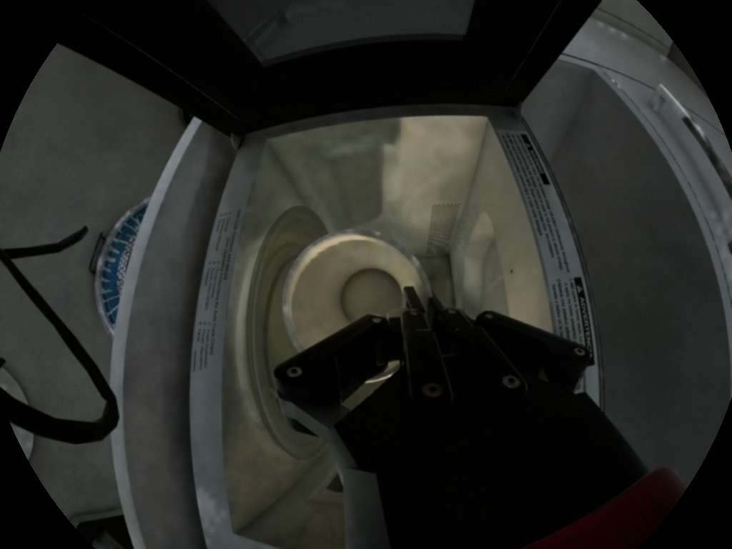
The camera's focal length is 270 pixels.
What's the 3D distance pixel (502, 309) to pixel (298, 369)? Roughly 24.2 cm.
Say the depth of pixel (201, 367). Roughly 14.1 cm.
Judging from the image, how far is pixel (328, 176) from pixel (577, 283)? Roughly 25.1 cm.
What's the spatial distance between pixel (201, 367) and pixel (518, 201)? Roughly 23.5 cm.
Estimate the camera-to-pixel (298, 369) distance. Roughly 8.3 cm.
